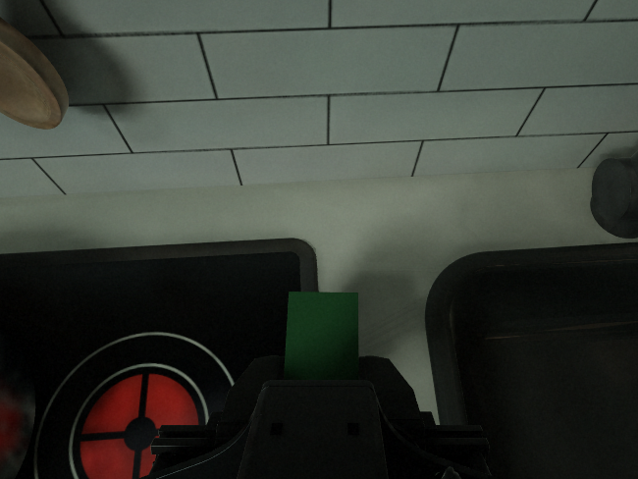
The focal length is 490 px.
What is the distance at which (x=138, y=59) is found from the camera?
0.634 ft

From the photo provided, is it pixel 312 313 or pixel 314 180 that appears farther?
pixel 314 180

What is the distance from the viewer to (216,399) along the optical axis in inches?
9.09

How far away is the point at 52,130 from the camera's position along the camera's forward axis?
0.230 meters

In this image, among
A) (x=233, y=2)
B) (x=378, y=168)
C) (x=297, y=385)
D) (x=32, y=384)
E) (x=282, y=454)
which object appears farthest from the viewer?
(x=378, y=168)

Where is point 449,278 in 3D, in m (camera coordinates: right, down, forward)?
(0.067, 0.020, 0.253)

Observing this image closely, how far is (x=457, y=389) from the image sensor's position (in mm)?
231

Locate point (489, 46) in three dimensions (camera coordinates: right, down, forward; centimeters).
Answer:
(6.9, -7.8, 19.4)

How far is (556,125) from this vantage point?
0.803ft

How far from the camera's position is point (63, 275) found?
257mm

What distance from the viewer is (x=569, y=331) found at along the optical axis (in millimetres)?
305

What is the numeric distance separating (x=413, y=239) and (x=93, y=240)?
17.2 cm

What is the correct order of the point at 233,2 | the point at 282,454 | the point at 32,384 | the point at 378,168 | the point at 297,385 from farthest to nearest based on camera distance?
1. the point at 378,168
2. the point at 32,384
3. the point at 233,2
4. the point at 297,385
5. the point at 282,454

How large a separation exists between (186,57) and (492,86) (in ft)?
0.432

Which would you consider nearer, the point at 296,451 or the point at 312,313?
the point at 296,451

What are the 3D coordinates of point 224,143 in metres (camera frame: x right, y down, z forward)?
(-0.047, -0.048, 0.246)

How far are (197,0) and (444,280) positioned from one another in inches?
6.68

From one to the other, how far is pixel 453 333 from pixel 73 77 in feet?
0.746

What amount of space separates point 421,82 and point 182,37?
100mm

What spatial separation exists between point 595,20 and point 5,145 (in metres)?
0.264

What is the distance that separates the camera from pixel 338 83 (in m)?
0.210

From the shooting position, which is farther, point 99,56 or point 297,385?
point 99,56

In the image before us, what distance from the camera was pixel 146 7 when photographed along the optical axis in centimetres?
17.2
